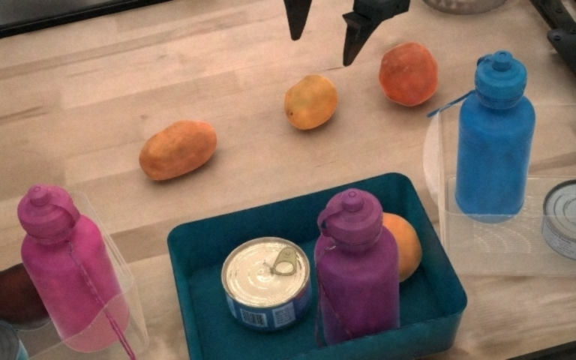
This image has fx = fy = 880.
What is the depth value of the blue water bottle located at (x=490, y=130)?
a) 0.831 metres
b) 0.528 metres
a)
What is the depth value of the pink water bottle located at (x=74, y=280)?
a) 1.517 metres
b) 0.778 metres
b)
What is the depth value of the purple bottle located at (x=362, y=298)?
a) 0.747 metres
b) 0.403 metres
a)
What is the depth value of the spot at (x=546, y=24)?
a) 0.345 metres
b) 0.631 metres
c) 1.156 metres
c)
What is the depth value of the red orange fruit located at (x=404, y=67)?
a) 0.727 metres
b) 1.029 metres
b)
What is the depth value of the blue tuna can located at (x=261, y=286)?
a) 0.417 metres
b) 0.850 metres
b)
